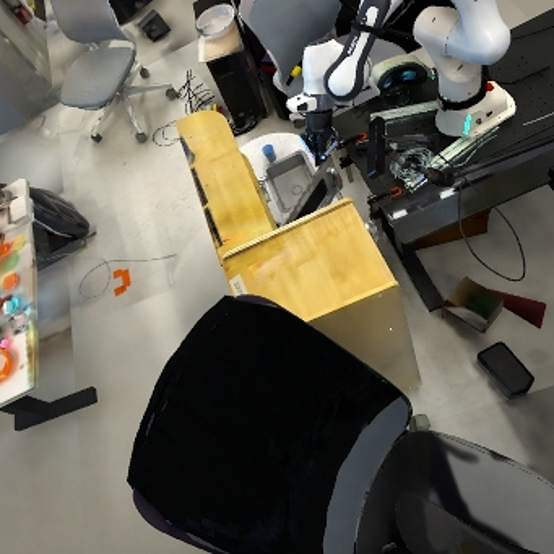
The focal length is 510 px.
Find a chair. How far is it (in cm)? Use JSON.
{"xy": [103, 77], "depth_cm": 309.7}
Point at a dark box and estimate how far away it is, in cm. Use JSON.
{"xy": [506, 364], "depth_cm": 184.7}
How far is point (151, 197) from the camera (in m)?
3.054
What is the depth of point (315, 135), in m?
1.474
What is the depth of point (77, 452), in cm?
246.7
